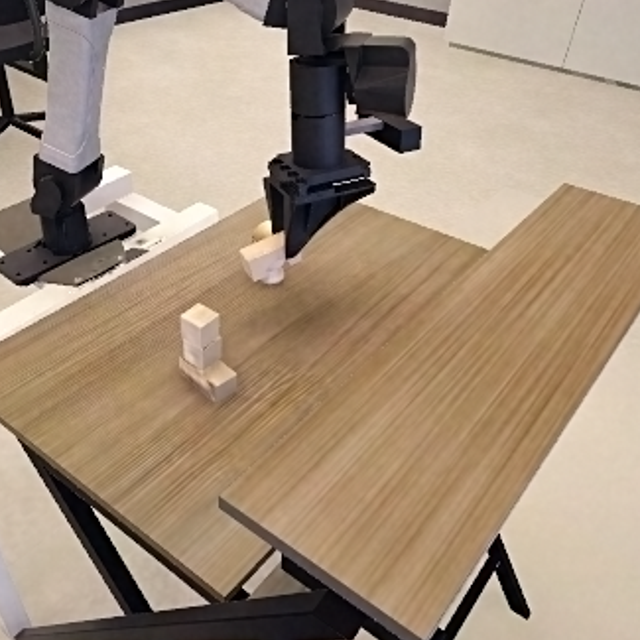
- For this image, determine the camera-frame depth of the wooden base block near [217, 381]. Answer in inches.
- It's roughly 25.6 inches from the lens.
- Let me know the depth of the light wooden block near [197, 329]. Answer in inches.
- Approximately 24.7 inches.
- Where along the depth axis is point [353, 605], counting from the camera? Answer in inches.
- It's roughly 15.4 inches from the lens.
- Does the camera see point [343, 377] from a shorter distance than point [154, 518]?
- No
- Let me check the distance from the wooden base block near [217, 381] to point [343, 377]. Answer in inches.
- roughly 5.6 inches
